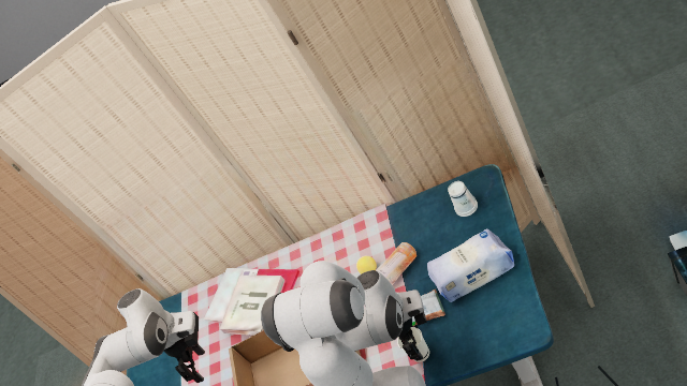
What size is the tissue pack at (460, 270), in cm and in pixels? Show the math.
Physical size ≈ 22.6 cm
Opposite edges: (435, 285), (504, 245)
Size in the image = √((504 - 435)² + (285 - 245)²) = 80 px
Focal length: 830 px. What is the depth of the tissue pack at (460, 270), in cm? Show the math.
Depth = focal length · physical size / size in the image = 830 · 22.6 / 80 = 234.5 cm
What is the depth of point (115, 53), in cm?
247.7
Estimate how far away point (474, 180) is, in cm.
266.4
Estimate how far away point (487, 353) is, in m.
2.239
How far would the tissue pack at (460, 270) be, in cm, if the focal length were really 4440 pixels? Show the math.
Depth = focal length · physical size / size in the image = 4440 · 22.6 / 80 = 1254.3 cm
